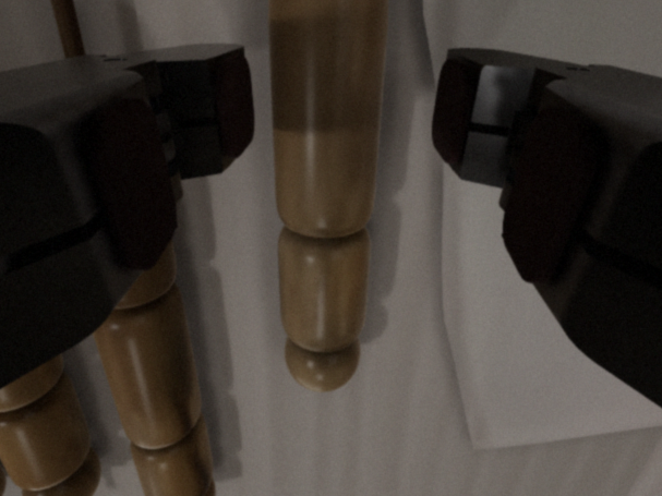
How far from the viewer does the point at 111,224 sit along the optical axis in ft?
0.203

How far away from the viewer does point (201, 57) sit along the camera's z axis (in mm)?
103

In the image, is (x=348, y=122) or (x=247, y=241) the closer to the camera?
(x=348, y=122)

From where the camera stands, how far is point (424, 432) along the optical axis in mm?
295

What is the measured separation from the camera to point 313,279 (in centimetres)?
17.5

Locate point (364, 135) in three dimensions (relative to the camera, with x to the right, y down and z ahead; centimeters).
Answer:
(1.4, -4.6, 14.9)

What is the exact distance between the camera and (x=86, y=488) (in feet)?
0.928

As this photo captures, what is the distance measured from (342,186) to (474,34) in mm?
89

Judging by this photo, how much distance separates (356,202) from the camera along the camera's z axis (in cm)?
16.1

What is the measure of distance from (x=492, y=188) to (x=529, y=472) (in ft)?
0.846

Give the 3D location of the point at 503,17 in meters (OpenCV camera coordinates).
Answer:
(0.074, -0.099, 0.156)

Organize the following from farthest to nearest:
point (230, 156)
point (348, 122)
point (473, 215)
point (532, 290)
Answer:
point (532, 290) > point (473, 215) > point (348, 122) > point (230, 156)

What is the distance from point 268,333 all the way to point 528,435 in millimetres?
201

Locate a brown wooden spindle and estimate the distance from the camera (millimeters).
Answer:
[159,379], 214 millimeters

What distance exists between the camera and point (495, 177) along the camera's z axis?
0.360 feet

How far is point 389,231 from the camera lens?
216 mm

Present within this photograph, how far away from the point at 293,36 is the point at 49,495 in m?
0.333

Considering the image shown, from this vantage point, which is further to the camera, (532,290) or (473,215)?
(532,290)
